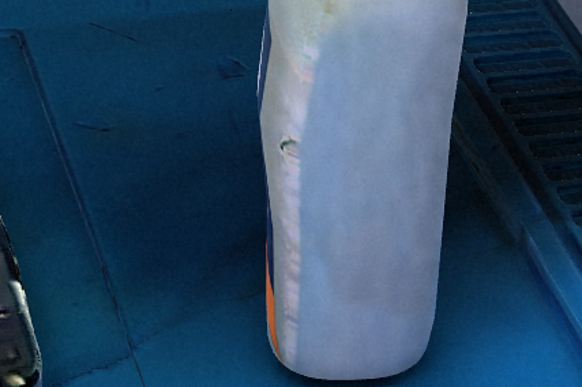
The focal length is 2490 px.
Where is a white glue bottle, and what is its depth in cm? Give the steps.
Location: (370, 221)
Endpoints: (257, 109), (450, 130)
Apparent size = √((450 − 257)² + (130 − 109)²) = 194 px
Real size ≈ 2.5 cm
Depth = focal length × real size ÷ apparent size = 2490 × 2.5 ÷ 194 = 32.1 cm
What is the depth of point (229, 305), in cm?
35.2
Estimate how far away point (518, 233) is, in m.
0.369
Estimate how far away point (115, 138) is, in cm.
38.6
